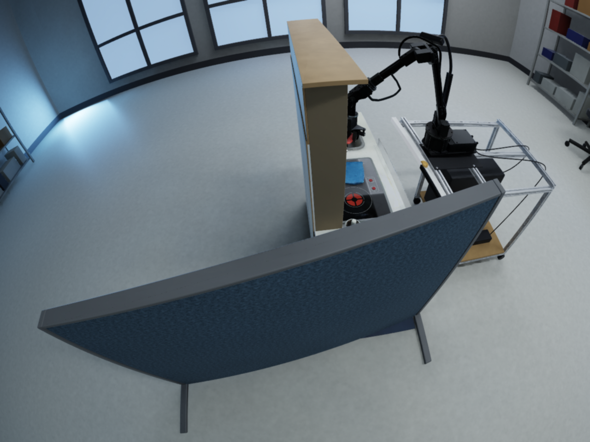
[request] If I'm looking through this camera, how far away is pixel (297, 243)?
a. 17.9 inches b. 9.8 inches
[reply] a. 17.9 inches
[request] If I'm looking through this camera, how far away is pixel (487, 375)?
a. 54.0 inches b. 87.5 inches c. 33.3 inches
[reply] c. 33.3 inches
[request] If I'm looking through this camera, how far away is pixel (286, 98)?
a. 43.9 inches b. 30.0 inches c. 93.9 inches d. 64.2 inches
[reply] c. 93.9 inches
